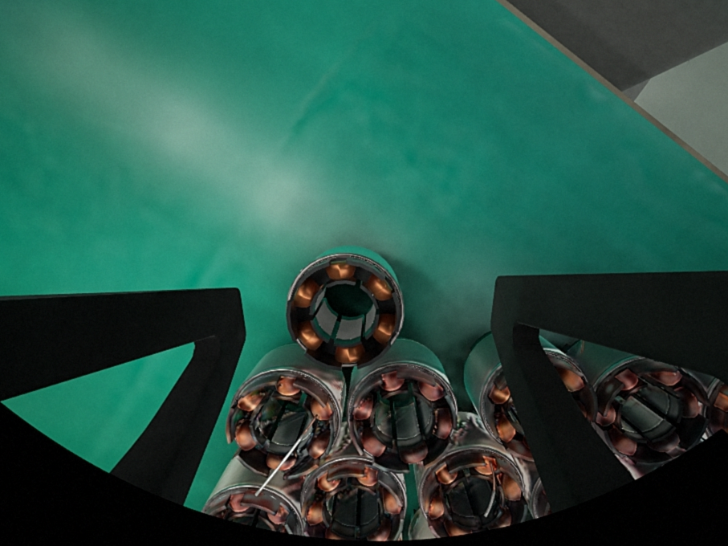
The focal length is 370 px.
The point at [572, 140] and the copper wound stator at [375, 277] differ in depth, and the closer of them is the copper wound stator at [375, 277].
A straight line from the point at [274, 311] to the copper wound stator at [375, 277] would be 6 centimeters long.
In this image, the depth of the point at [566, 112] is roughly 16 centimeters.
